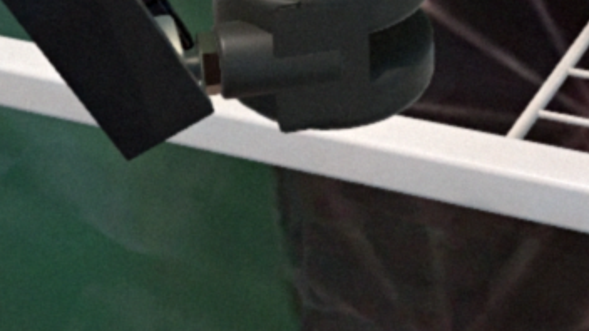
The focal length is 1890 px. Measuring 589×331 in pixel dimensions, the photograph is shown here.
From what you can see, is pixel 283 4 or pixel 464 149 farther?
pixel 464 149

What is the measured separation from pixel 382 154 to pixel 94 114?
0.160 metres

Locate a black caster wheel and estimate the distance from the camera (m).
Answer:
(318, 66), 0.427 m

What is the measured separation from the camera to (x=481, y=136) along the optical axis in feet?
1.814

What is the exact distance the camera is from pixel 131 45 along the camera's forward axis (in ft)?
1.322

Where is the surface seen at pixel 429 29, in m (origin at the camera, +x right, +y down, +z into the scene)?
(0.032, -0.033, 0.451)

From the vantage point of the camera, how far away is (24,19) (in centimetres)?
39.3

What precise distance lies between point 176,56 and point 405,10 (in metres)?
0.056

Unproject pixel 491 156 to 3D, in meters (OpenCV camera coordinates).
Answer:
(0.057, -0.003, 0.544)

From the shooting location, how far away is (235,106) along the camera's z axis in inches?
22.73

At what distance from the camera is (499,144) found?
21.60 inches

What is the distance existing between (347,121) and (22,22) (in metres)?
0.085

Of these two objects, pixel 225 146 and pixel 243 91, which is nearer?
pixel 243 91

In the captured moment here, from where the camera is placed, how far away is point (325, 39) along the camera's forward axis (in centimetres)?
42.4

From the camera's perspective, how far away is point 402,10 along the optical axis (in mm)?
429

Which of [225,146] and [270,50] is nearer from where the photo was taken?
[270,50]

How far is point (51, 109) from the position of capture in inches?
23.99

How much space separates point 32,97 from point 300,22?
8.21 inches
